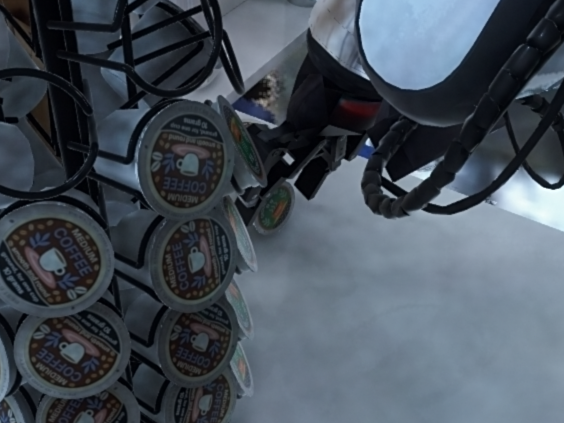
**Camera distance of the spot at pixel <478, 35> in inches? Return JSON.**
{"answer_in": 13.3}

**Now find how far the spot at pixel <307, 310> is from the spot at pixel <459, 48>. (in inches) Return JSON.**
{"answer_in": 12.1}

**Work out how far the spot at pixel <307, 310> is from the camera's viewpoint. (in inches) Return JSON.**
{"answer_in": 23.7}

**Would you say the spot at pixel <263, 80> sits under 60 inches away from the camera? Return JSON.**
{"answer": true}

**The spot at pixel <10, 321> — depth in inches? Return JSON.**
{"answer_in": 15.0}

